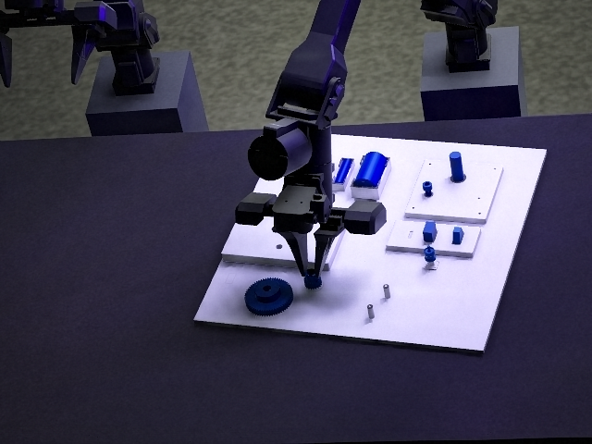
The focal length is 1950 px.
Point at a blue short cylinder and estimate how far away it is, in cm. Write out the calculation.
Position in the image: (453, 156)
Opposite edges: (454, 151), (458, 182)
Apparent size = sqrt((458 - 454)**2 + (182 - 151)**2) = 31 px
Real size ~ 4.4 cm
Depth = focal length * real size / apparent size = 1950 * 4.4 / 31 = 276.8 cm
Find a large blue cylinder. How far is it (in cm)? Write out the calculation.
Position in the image: (376, 165)
Opposite edges: (360, 166), (381, 175)
Apparent size = sqrt((381 - 360)**2 + (175 - 166)**2) = 23 px
Real size ~ 3.1 cm
Depth = focal length * real size / apparent size = 1950 * 3.1 / 23 = 262.8 cm
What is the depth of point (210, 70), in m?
4.38
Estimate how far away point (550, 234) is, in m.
2.54
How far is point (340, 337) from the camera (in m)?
2.45
